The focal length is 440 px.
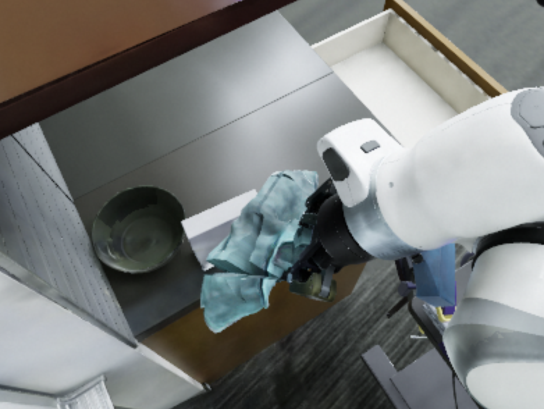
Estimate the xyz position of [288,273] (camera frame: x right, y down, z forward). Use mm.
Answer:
(20, 80, 516)

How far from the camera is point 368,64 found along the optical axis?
1.216m

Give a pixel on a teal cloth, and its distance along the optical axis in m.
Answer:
(252, 260), 0.501 m

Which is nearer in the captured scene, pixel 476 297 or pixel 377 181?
pixel 476 297

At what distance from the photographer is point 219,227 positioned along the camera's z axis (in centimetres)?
69.2

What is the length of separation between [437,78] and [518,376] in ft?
3.342

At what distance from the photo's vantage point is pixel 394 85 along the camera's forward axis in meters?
1.179

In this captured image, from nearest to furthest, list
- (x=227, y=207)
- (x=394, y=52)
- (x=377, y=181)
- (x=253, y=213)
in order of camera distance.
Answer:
(x=377, y=181)
(x=253, y=213)
(x=227, y=207)
(x=394, y=52)

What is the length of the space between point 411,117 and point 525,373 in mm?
958

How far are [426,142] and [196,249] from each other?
0.485 m

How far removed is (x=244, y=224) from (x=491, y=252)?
303 mm

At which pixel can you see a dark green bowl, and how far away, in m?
(120, 237), 0.793 m

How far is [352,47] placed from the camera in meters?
1.201

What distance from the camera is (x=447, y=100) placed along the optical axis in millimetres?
1144

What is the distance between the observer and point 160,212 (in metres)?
0.809

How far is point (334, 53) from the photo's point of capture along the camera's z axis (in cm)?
117.6

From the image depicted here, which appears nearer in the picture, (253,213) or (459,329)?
(459,329)

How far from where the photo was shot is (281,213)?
569mm

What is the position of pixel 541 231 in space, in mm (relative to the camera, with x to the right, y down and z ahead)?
(182, 18, 297)
